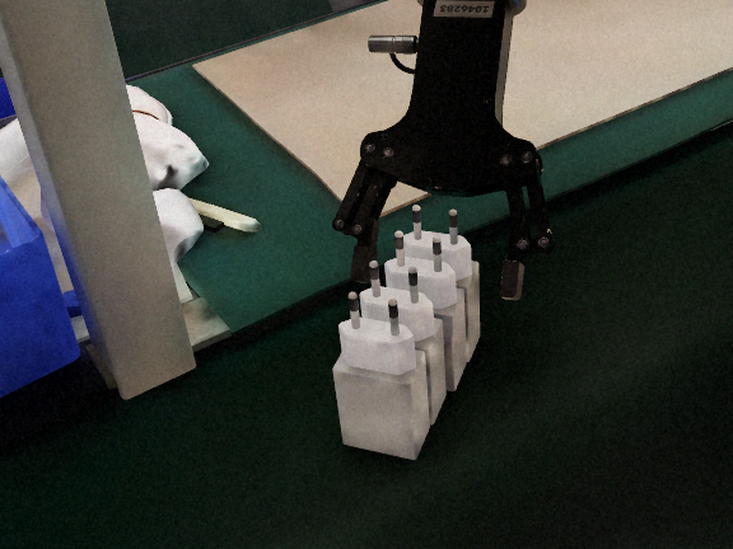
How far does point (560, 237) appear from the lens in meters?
0.587

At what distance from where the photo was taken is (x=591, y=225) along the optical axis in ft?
1.950

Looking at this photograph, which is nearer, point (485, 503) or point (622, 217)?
point (485, 503)

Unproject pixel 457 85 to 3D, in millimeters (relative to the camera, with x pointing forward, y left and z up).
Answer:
(493, -46, 95)

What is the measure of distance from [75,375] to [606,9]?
537 millimetres

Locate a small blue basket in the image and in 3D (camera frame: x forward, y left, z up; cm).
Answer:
(9,306), at (46.8, 17.3, -1.6)

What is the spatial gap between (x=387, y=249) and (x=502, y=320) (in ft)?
0.273

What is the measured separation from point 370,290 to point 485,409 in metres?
0.085

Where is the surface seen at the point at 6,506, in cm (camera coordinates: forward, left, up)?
(45.2, 16.8, -10.9)

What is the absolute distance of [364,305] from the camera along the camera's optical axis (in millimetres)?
448

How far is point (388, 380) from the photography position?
42.8cm

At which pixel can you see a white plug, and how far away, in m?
[386, 395], 0.434 m

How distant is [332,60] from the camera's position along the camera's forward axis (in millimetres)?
782

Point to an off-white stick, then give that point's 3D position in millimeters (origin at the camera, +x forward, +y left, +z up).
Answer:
(214, 212), at (611, 96, 39)

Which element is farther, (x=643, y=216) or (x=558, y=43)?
(x=558, y=43)

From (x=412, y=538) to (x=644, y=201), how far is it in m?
0.290

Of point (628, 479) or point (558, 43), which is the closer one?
point (628, 479)

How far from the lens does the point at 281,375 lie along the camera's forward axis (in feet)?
1.671

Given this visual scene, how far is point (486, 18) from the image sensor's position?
0.492 meters

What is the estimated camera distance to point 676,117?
0.666 metres
